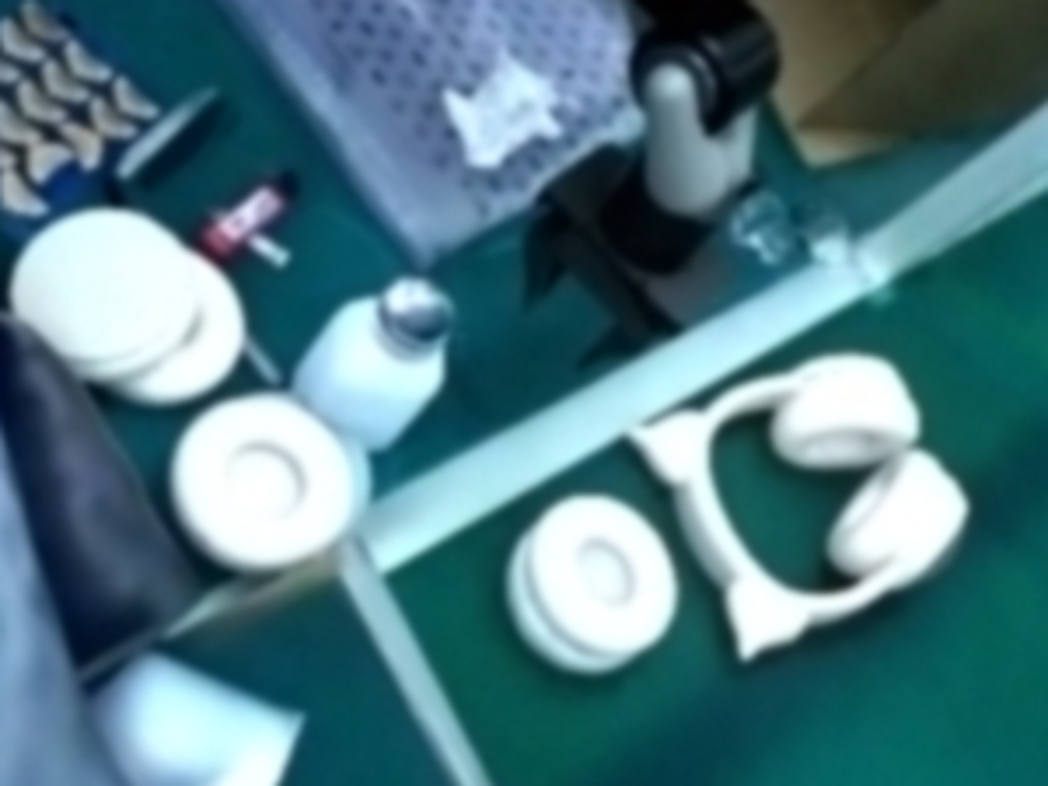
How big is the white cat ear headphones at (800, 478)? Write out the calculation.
True size ~ 15.8 cm
Opposite edges: (756, 380), (858, 607)
Size in the image = sqrt((858 - 756)**2 + (607 - 380)**2) = 249 px
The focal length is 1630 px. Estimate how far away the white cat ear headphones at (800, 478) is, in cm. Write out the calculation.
Distance from the camera = focal length * true size / size in the image = 1630 * 15.8 / 249 = 103.4 cm
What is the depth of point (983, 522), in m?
1.199
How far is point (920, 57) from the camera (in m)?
1.201
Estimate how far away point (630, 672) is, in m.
0.965
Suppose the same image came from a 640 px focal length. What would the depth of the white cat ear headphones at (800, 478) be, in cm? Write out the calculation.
Distance from the camera = focal length * true size / size in the image = 640 * 15.8 / 249 = 40.6 cm
